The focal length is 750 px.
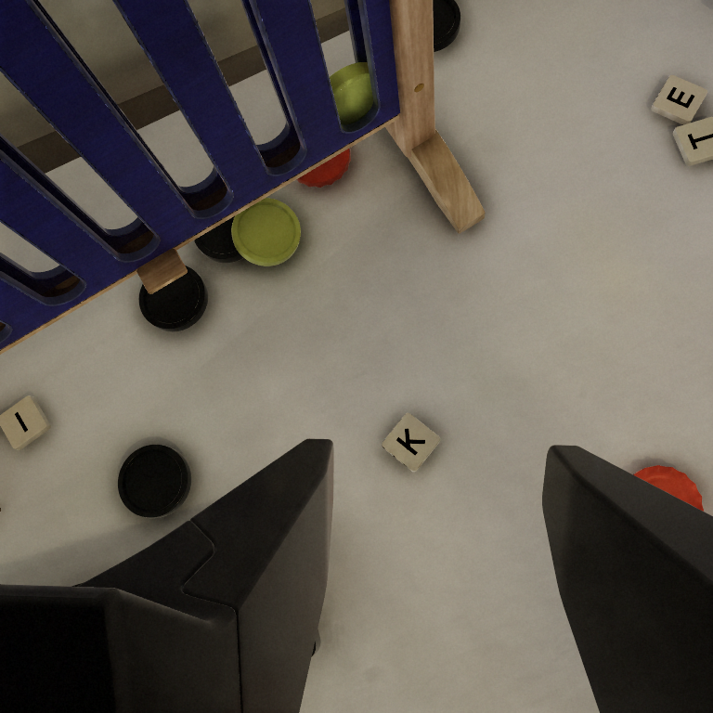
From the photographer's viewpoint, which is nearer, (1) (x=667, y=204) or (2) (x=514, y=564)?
(2) (x=514, y=564)

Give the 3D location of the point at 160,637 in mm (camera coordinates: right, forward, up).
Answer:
(-12, 45, -17)

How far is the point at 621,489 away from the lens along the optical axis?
89 mm

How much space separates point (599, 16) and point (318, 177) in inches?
6.39

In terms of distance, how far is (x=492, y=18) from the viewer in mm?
382

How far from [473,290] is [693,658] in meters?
0.29

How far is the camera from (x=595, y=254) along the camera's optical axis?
0.34 meters

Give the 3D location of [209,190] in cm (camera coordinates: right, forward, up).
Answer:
(-6.2, 31.6, 7.0)

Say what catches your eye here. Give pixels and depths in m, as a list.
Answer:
- yellow-green chip (273,244): 0.356 m
- blue game board (95,252): 0.288 m
- letter tile (26,419): 0.354 m

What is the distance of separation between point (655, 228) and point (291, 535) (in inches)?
12.32

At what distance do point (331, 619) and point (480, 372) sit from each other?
0.411ft

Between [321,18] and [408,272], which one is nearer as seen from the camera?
[408,272]

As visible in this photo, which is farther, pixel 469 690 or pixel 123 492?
pixel 123 492

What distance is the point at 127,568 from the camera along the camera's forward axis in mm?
66

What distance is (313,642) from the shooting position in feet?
0.31

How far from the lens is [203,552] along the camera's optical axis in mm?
70

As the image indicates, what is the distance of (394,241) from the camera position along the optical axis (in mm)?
359

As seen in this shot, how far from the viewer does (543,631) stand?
309mm
